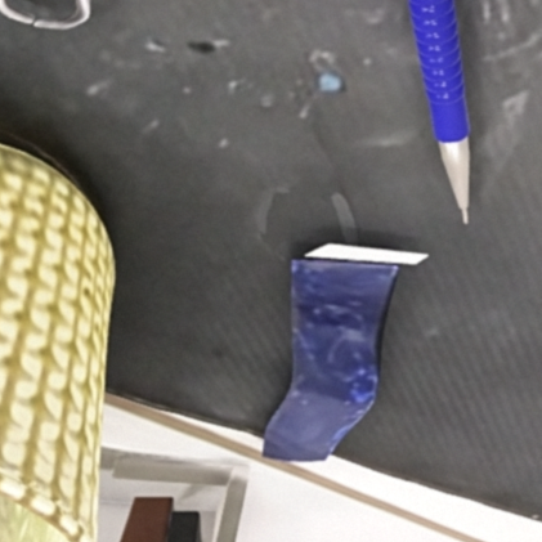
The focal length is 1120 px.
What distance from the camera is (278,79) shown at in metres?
0.21

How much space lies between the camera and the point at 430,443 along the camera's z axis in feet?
0.97

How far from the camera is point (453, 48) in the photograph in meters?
0.20

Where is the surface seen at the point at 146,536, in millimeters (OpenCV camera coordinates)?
(-13, 27, 120)

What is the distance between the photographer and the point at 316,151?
225 millimetres

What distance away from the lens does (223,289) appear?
0.837 ft

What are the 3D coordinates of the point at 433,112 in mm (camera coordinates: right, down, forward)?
(31, -30, 209)

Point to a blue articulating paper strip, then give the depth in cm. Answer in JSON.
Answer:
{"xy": [331, 335], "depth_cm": 26.0}

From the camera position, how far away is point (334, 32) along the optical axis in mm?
204

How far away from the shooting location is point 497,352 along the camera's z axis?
26.8 cm

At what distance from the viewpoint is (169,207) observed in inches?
9.35
